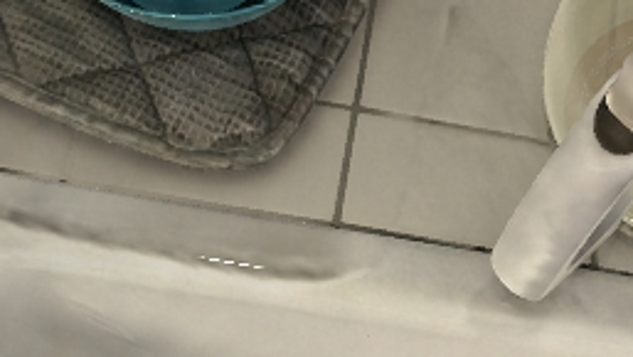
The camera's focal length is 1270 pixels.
sensor-to-surface at (277,77) distance (centimeters):
55.0
the surface at (232,185) camera distance (centimeters):
53.8
the surface at (397,18) distance from viewpoint (centimeters):
57.9
